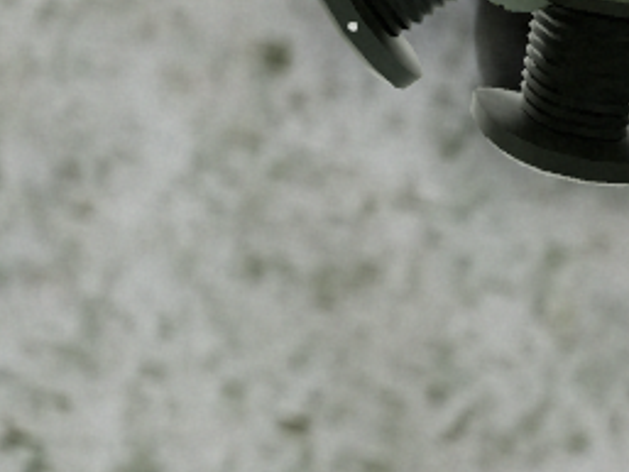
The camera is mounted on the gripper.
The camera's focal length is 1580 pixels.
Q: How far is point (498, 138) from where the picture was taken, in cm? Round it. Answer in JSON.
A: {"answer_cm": 18}
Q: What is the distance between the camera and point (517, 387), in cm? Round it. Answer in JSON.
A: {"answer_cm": 22}
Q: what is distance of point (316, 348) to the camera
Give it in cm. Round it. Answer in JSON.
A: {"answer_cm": 21}
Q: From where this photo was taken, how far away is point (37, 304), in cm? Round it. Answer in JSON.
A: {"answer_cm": 21}
